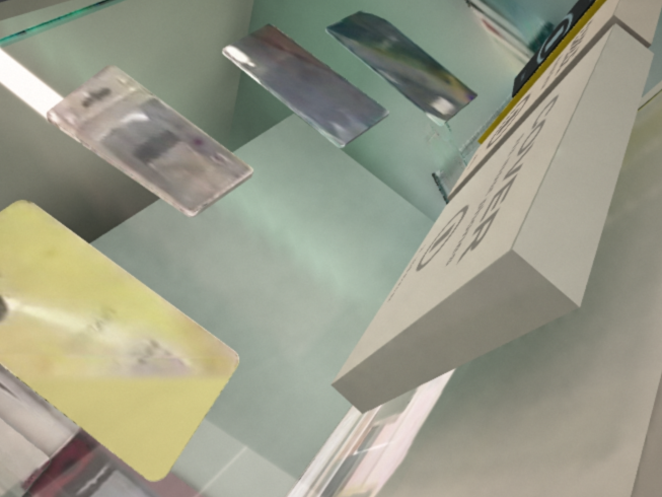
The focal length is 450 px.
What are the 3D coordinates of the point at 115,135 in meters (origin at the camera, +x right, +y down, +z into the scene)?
(-0.153, -0.081, 0.332)

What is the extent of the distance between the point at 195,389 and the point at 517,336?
0.602 ft

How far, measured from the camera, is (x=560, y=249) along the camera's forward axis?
0.149 metres

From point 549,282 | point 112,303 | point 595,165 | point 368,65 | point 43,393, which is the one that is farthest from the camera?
point 368,65

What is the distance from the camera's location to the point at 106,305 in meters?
0.271

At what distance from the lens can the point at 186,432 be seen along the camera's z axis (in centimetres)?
25.1

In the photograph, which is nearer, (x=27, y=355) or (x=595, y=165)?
(x=595, y=165)

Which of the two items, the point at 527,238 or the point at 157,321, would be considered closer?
the point at 527,238

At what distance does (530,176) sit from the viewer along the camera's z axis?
0.184 m

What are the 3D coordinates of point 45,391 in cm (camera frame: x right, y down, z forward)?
(-14.8, 7.4, 24.1)

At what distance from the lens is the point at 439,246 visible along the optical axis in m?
0.278

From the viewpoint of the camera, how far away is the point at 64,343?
0.254 meters

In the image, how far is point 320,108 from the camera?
0.414 metres

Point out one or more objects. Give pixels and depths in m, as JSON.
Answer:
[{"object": "yellow phone cover", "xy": [42, 302], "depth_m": 0.261}, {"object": "off-white box", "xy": [502, 237], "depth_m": 0.160}, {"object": "translucent phone cover", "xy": [190, 165], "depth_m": 0.339}]

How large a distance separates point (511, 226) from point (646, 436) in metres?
0.080

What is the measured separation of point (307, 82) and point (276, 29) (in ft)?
0.230

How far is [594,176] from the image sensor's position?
17.5 centimetres

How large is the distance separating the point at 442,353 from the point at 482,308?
41mm
